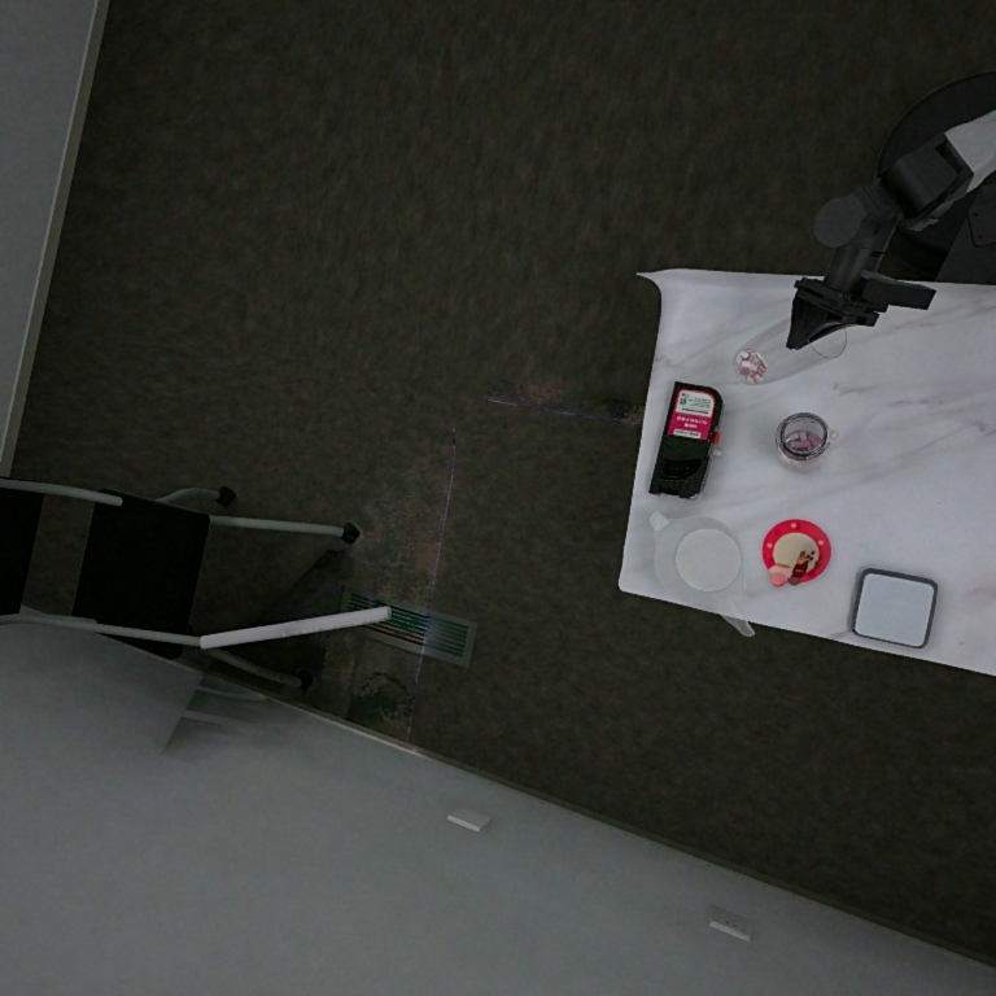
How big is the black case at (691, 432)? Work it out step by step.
True size ≈ 20.9 cm
Opposite edges: (676, 496), (702, 386)
Size in pixels = √((702 − 676)² + (496 − 386)²) = 113 px
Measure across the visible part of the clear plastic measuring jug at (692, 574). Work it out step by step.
True size ≈ 15.7 cm
Opposite edges: (658, 579), (745, 568)
Size in pixels = √((745 − 658)² + (579 − 568)²) = 88 px
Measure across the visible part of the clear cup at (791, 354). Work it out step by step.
True size ≈ 8.3 cm
Opposite edges: (778, 322), (799, 373)
Size in pixels = √((799 − 778)² + (373 − 322)²) = 55 px
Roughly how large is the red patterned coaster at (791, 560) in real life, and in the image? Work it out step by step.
True size ≈ 11.4 cm
Opposite edges: (786, 520), (806, 581)
Size in pixels = √((806 − 786)² + (581 − 520)²) = 64 px
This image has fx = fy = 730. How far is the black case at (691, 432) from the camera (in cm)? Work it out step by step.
Distance from the camera = focal length × true size ÷ size in pixels = 730 × 20.9 ÷ 113 = 135.0 cm
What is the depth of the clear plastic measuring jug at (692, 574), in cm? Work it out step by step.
Distance from the camera = focal length × true size ÷ size in pixels = 730 × 15.7 ÷ 88 = 130.2 cm
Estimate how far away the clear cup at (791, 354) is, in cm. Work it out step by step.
Distance from the camera = focal length × true size ÷ size in pixels = 730 × 8.3 ÷ 55 = 110.2 cm
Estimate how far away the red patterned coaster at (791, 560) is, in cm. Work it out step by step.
Distance from the camera = focal length × true size ÷ size in pixels = 730 × 11.4 ÷ 64 = 130.0 cm
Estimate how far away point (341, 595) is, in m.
2.491
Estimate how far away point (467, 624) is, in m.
2.308
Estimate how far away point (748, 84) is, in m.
2.119
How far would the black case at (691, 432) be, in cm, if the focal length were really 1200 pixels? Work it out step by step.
Distance from the camera = focal length × true size ÷ size in pixels = 1200 × 20.9 ÷ 113 = 221.9 cm
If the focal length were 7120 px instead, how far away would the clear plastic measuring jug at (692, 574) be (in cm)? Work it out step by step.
Distance from the camera = focal length × true size ÷ size in pixels = 7120 × 15.7 ÷ 88 = 1270.3 cm
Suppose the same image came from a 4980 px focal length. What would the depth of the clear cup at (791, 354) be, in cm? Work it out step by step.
Distance from the camera = focal length × true size ÷ size in pixels = 4980 × 8.3 ÷ 55 = 751.5 cm
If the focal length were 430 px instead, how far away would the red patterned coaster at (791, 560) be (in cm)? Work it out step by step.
Distance from the camera = focal length × true size ÷ size in pixels = 430 × 11.4 ÷ 64 = 76.6 cm
